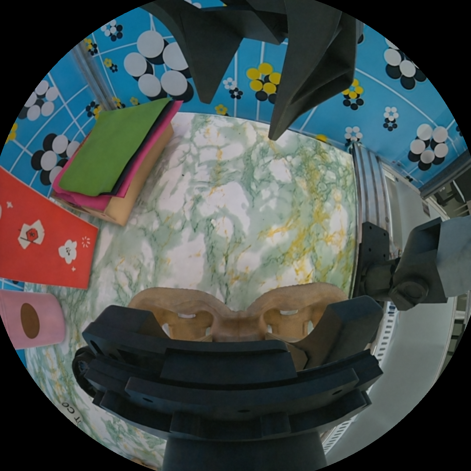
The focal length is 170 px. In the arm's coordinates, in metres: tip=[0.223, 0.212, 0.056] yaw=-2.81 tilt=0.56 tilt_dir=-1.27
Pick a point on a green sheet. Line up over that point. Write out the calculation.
Green sheet: pixel (129, 124)
Where the gripper would land: (237, 322)
Offset right in the image: about -0.177 m
Offset up in the image: about 0.301 m
Image right, in the arm's axes = (cos(yaw), sin(yaw)) = (cos(-2.81), sin(-2.81)) = (-0.946, -0.326)
Image up, in the arm's axes = (-sin(yaw), cos(yaw)) = (0.326, -0.946)
Move = offset right * image right + offset up * image up = -0.177 * (-0.946, -0.326) + 0.301 * (0.326, -0.946) = (0.266, -0.227) m
Target = tip + move = (0.223, 0.212) + (0.266, -0.227) = (0.489, -0.015) m
Distance to move = sqrt(0.266^2 + (-0.227)^2) = 0.350 m
Already lined up (within 0.02 m)? 0.350 >= 0.02, so no
